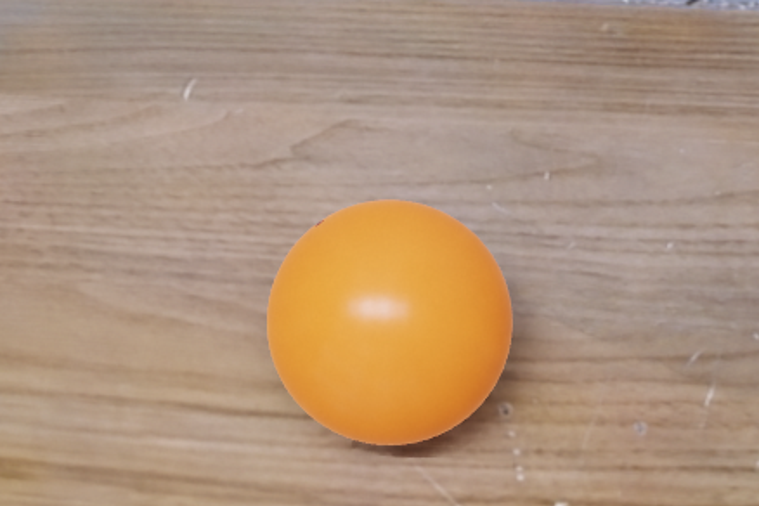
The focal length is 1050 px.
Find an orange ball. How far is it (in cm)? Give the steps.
Pixel: (392, 347)
Edges: (389, 199), (389, 445)
Apparent size = 445 − 199 = 246 px
Real size ≈ 7.2 cm
Distance from the camera = focal length × real size / apparent size = 1050 × 7.2 / 246 = 30.7 cm
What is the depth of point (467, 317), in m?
0.292
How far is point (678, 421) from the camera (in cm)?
35.0
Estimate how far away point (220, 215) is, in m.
0.381
